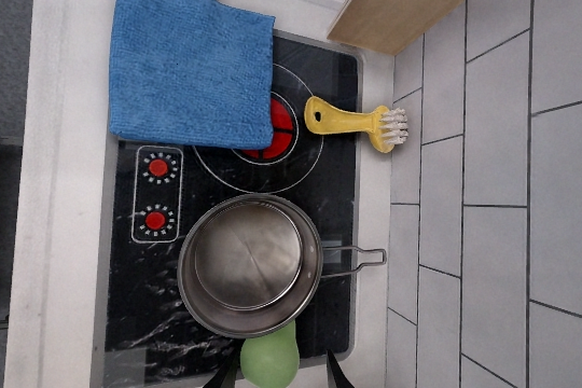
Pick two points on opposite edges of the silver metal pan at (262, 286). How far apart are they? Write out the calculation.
True size: about 9.3 cm
Edge pixels: (234, 197), (304, 309)
Size in pixels = sqrt((304 - 234)^2 + (309 - 197)^2) = 132 px
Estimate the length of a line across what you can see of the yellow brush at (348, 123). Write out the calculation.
True size: about 9.1 cm
Edge pixels: (304, 117), (407, 132)
Size in pixels = sqrt((407 - 304)^2 + (132 - 117)^2) = 104 px
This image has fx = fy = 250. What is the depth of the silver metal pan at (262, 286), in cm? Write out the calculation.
Distance from the camera = focal length * true size / size in pixels = 250 * 9.3 / 132 = 17.6 cm
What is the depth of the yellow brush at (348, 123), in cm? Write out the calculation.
Distance from the camera = focal length * true size / size in pixels = 250 * 9.1 / 104 = 21.9 cm
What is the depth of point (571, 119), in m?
0.118
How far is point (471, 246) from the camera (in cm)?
16.1
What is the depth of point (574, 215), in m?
0.116
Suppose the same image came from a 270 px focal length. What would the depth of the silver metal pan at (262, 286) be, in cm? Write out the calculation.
Distance from the camera = focal length * true size / size in pixels = 270 * 9.3 / 132 = 19.0 cm
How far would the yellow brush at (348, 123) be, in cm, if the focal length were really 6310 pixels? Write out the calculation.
Distance from the camera = focal length * true size / size in pixels = 6310 * 9.1 / 104 = 552.1 cm
